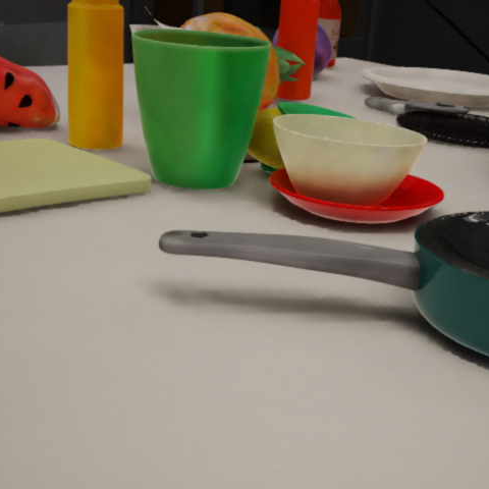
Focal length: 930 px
the green cup near x=222, y=88 - width ... 6 cm
nearest to cam (the yellow mustard bottle near x=89, y=62|the small cream bowl) ... the small cream bowl
